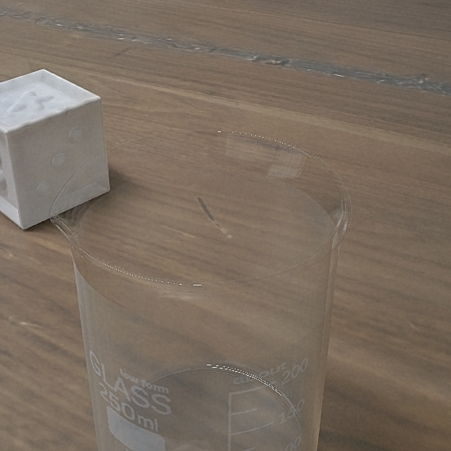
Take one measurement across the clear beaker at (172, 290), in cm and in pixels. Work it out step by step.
Physical span ≈ 6.3 cm
Edges: (77, 290), (334, 290)
Apparent span = 334 - 77 = 257 px
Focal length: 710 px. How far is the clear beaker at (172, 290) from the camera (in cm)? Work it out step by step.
Depth = focal length · physical span / apparent span = 710 · 6.3 / 257 = 17.4 cm
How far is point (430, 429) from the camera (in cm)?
23.3
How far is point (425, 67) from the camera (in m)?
0.492
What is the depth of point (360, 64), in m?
0.502
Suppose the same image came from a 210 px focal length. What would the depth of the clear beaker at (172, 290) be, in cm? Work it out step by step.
Depth = focal length · physical span / apparent span = 210 · 6.3 / 257 = 5.1 cm
